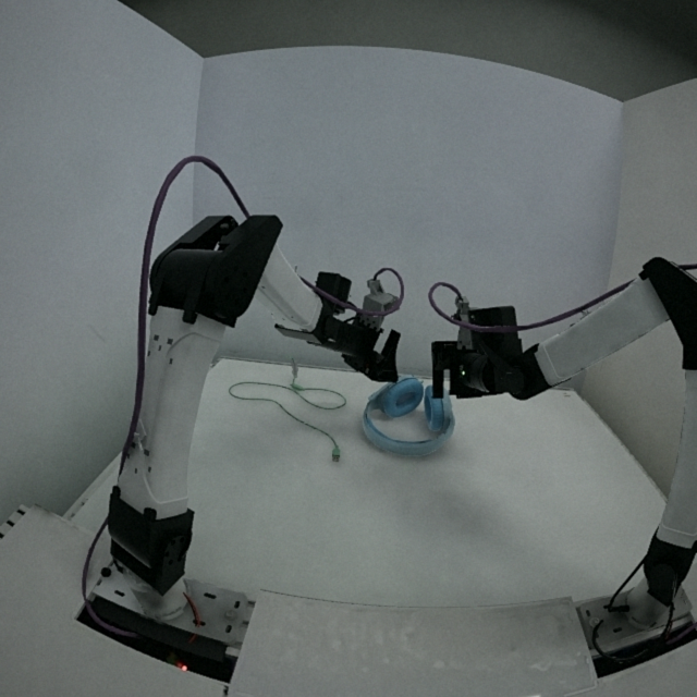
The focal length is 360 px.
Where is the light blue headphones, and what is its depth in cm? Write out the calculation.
Position in the image: (388, 398)
Edge pixels: (368, 402), (454, 431)
Size in the image = √((454 − 368)² + (431 − 402)²) = 91 px
True size ≈ 19.5 cm
Distance from the camera = focal length × true size / size in the image = 360 × 19.5 / 91 = 77.1 cm
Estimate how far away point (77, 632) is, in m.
0.235
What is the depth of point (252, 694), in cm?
22.9
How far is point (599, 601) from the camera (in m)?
0.311
